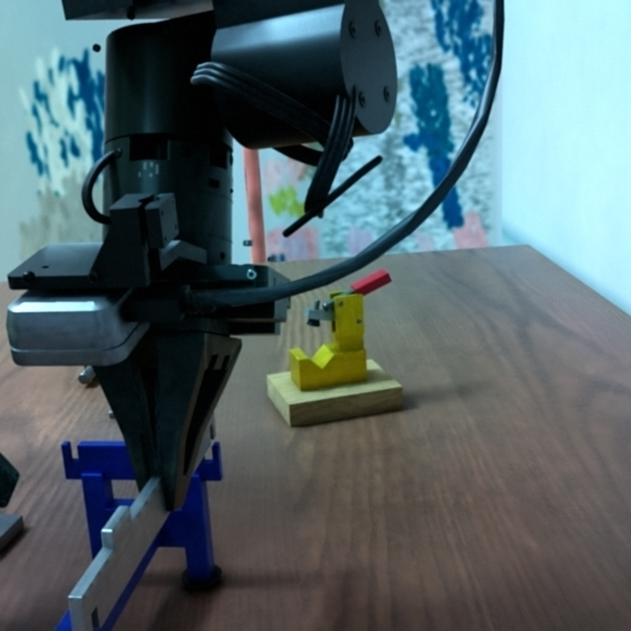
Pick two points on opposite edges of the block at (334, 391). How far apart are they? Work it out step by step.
Actual size ≈ 9.9 cm
Edges: (272, 401), (397, 382)
Size in the image = √((397 − 272)² + (401 − 382)²) = 126 px
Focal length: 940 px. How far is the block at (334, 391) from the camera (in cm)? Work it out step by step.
Distance = focal length × actual size / size in the image = 940 × 9.9 / 126 = 73.9 cm
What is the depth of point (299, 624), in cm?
46.3
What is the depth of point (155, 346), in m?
0.414
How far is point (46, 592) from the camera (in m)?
0.502
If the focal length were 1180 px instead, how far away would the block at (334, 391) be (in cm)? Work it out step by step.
Distance = focal length × actual size / size in the image = 1180 × 9.9 / 126 = 92.7 cm
